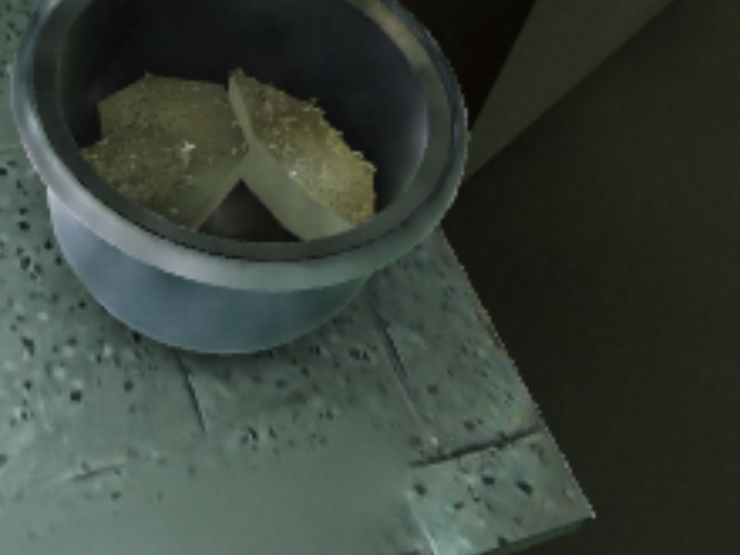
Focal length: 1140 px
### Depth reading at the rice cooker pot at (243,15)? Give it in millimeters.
878 millimeters

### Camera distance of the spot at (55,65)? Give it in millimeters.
735 millimeters

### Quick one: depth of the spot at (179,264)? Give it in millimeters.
673 millimeters

